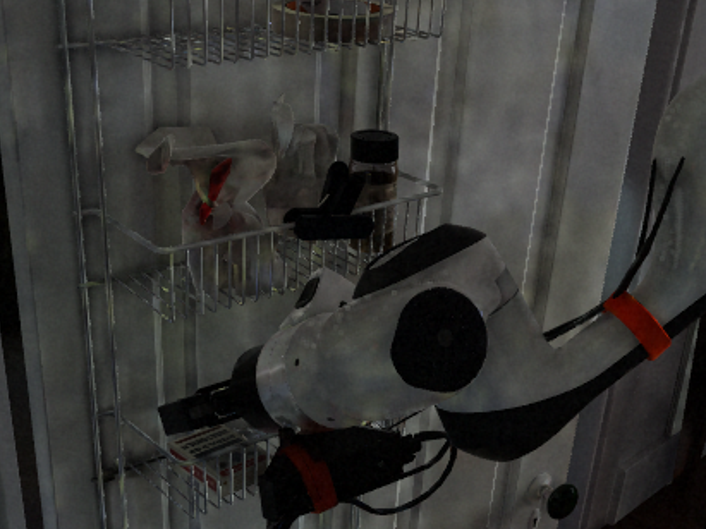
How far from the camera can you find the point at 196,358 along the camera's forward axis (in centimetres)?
97.3

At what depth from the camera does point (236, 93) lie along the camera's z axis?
35.88 inches

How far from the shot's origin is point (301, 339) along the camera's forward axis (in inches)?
29.34

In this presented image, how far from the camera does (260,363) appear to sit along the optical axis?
78.1 centimetres

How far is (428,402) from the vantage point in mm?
674

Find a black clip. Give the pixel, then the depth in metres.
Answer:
(323, 224), 0.848 metres

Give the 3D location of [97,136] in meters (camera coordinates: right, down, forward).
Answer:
(-0.199, -0.097, 0.805)

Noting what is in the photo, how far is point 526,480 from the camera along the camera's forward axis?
140.0 cm

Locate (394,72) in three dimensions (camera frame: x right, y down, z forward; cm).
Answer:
(3.7, -17.8, 101.4)

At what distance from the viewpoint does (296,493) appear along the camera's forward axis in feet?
2.553

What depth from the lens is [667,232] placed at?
0.769 metres

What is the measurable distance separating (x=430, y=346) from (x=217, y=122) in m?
0.345
